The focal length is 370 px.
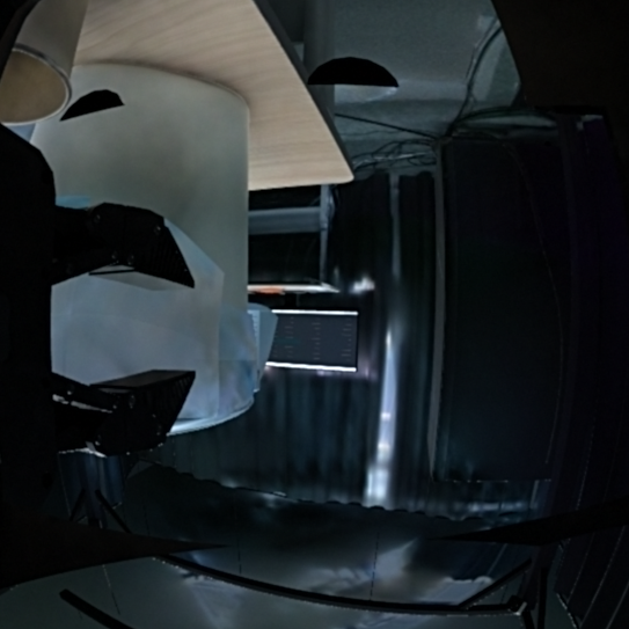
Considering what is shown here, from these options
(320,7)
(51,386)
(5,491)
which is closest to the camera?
(5,491)

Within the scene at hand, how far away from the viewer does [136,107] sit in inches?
7.90

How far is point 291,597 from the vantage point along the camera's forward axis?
1.329m

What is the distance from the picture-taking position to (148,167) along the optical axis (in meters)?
0.208

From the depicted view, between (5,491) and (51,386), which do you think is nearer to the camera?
(5,491)

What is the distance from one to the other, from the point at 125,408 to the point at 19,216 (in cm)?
8.8

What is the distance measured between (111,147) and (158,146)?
0.031 m

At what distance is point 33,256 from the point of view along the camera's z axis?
0.064 m

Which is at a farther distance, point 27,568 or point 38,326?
point 38,326

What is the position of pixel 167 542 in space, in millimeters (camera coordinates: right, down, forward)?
(-7, 10, 14)

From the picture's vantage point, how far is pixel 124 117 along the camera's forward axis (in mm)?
197

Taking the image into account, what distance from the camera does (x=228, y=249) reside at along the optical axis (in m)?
0.250

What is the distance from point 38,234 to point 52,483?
0.184ft

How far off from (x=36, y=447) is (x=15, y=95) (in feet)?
0.559

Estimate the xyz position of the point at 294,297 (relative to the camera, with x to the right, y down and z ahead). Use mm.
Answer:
(-113, -100, 2137)

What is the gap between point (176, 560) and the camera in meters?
1.489

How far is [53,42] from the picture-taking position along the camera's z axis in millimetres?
89

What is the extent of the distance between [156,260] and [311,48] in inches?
13.34

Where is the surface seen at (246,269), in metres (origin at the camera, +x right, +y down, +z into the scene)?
(-0.051, -0.034, 0.277)

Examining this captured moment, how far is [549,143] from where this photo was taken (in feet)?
4.590

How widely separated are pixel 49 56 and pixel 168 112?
13.3 centimetres

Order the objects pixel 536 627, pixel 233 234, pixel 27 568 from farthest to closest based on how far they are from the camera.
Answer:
pixel 536 627 → pixel 233 234 → pixel 27 568

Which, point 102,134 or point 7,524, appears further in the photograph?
point 102,134
